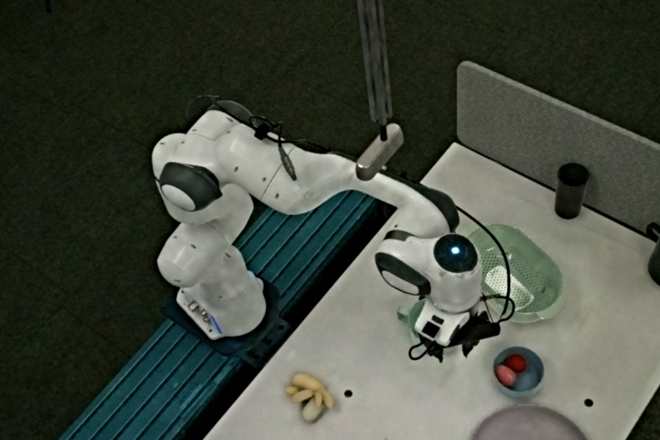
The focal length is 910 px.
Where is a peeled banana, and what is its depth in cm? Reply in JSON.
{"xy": [308, 389], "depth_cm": 211.7}
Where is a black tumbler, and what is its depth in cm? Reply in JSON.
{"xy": [566, 201], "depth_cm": 225.4}
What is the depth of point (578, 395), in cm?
205.7
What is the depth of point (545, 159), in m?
2.306
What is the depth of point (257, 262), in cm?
237.2
